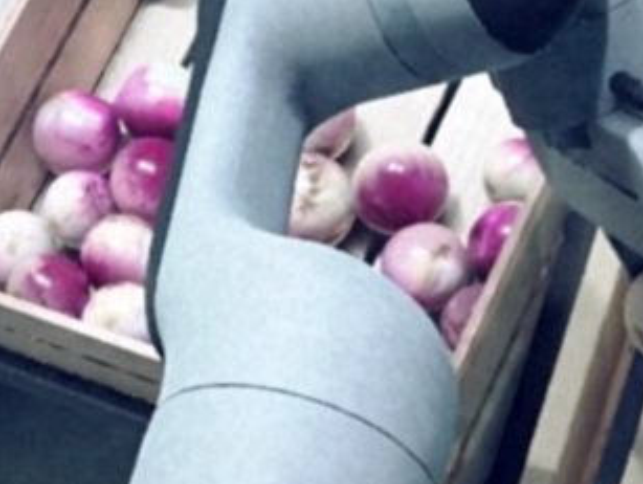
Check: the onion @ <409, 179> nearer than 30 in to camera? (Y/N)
N
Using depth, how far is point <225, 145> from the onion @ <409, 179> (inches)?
about 17.8 in
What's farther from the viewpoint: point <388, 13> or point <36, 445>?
point <36, 445>
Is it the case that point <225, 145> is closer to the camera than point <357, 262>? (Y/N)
N
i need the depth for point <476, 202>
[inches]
about 49.6 in
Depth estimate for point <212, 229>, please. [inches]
about 28.1 in
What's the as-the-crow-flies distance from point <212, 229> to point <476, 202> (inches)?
about 22.3 in
